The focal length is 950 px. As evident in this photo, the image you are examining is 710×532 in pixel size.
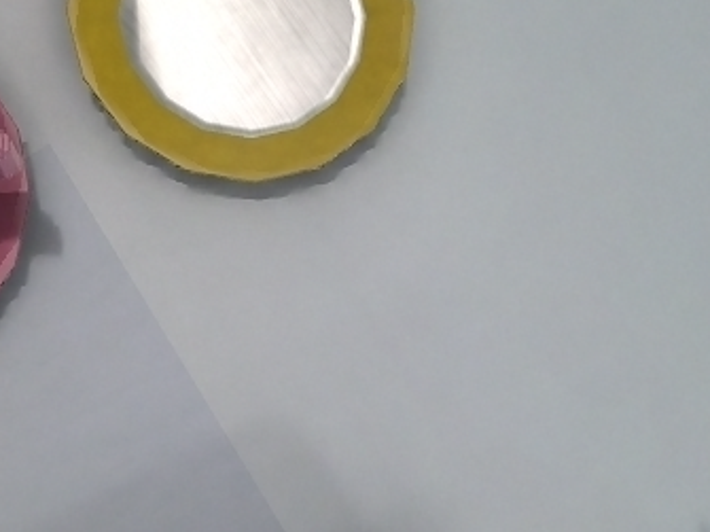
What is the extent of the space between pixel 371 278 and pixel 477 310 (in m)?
0.032

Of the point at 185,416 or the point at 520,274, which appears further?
the point at 520,274

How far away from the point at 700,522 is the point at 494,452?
0.210 feet

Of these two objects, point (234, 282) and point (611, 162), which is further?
point (611, 162)

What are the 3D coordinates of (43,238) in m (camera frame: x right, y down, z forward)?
(-0.083, -0.007, 0.253)

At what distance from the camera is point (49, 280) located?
0.825 feet

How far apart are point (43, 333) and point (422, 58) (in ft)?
0.429

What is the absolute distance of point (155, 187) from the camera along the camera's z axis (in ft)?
0.852

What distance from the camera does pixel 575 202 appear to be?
0.280m

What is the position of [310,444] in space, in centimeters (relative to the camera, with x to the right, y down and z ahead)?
(-1.2, 4.9, 25.8)

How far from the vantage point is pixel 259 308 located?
10.24 inches

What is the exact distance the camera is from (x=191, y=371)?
0.255m

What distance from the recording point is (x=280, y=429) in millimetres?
257

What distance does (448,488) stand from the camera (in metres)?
0.262

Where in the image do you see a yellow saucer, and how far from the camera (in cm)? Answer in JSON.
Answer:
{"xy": [181, 37], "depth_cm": 26.2}

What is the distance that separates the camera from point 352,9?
271 mm

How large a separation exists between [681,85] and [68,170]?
0.590 feet

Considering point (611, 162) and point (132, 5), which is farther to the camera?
point (611, 162)
